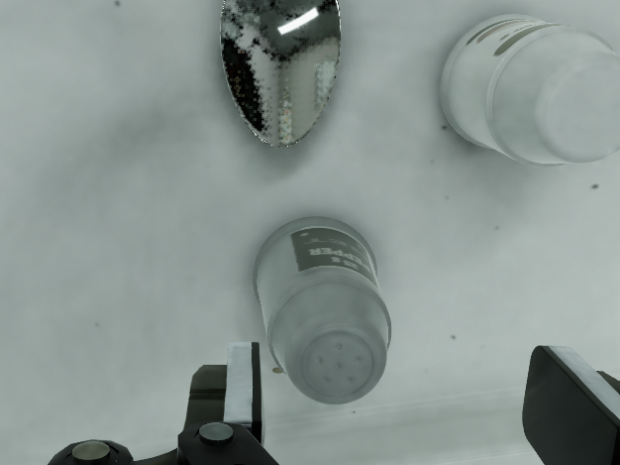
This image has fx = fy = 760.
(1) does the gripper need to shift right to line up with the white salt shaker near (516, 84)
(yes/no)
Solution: Yes
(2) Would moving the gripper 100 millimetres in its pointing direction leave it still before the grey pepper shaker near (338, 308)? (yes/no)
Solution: No
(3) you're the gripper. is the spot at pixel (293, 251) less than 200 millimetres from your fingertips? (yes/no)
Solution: Yes
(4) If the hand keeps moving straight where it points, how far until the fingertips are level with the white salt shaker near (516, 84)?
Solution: Still 55 millimetres.
